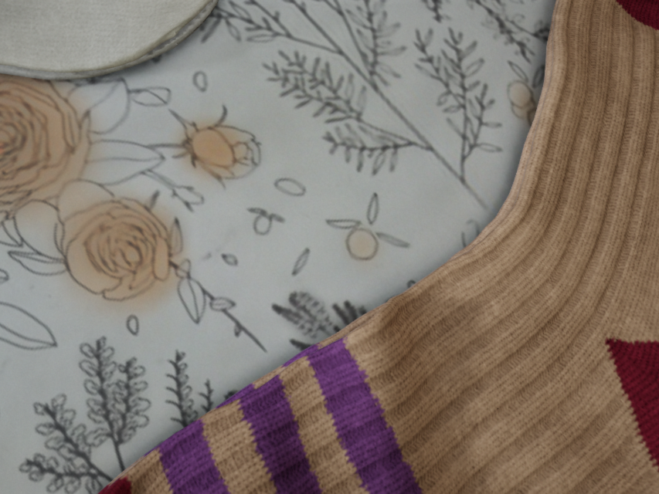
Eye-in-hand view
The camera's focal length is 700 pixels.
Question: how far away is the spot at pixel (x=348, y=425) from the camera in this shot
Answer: 164 millimeters

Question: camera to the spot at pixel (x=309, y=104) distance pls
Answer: 205 millimeters

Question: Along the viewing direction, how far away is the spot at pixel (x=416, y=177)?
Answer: 207 millimeters

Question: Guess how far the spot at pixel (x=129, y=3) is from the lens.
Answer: 190 millimeters

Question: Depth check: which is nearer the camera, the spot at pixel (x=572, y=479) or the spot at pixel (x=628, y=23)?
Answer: The spot at pixel (x=572, y=479)

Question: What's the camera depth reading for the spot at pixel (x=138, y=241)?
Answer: 180 millimeters

